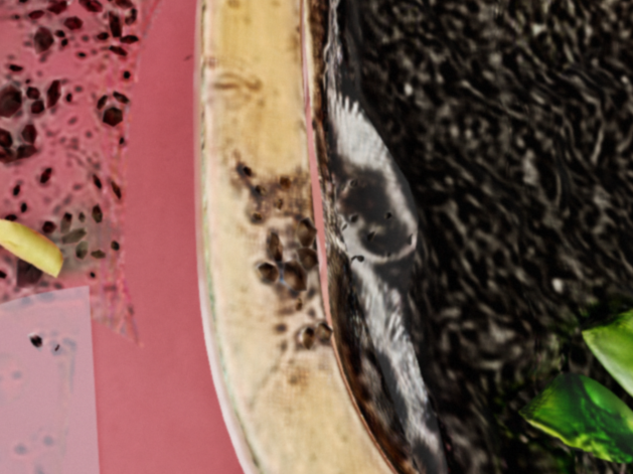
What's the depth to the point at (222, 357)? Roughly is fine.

22cm

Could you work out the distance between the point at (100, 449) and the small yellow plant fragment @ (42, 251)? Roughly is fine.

7cm

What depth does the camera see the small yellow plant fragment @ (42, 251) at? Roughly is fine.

31cm

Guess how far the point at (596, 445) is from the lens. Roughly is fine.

24cm

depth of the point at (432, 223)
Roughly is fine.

25cm

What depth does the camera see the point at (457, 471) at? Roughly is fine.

22cm

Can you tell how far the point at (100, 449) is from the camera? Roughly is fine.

30cm

